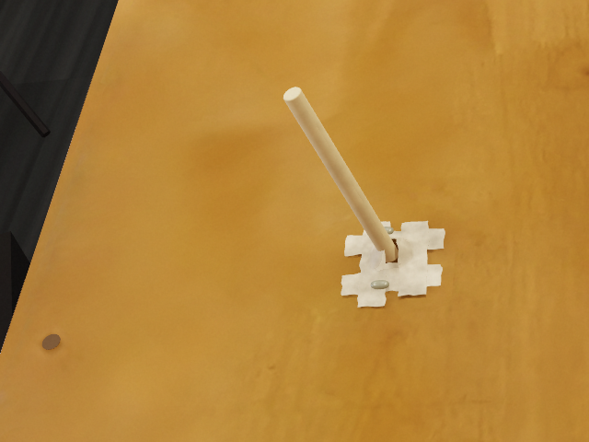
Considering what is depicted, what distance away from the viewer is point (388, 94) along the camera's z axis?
594 mm

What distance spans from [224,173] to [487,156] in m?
0.12

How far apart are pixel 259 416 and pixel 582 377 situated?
12.5 centimetres

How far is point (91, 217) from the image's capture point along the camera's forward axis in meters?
0.59

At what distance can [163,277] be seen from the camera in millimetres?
547

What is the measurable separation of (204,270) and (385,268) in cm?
8.4

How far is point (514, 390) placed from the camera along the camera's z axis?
0.46 m

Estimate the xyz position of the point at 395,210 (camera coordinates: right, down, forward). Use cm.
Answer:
(4.5, -0.5, 54.1)

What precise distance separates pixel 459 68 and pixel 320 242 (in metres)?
0.12

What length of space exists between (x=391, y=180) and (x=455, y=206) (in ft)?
0.12

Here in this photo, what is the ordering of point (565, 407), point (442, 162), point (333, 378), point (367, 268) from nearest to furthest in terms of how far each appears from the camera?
point (565, 407) < point (333, 378) < point (367, 268) < point (442, 162)

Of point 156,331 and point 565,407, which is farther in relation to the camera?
point 156,331

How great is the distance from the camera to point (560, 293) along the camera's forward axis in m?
0.49

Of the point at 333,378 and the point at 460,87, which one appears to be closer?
the point at 333,378

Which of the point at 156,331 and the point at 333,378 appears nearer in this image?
the point at 333,378

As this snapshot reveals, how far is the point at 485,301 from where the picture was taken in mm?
494

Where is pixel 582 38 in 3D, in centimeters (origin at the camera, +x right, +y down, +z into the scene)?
(13.8, -8.8, 58.8)

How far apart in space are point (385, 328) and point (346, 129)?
0.12m

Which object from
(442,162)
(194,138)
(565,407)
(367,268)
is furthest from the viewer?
(194,138)

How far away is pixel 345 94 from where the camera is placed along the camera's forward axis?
23.70 inches

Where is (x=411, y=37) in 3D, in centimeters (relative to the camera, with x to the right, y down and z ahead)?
(5.9, -9.3, 62.0)

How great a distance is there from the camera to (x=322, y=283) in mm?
522

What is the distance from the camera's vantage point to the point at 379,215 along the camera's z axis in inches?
21.30
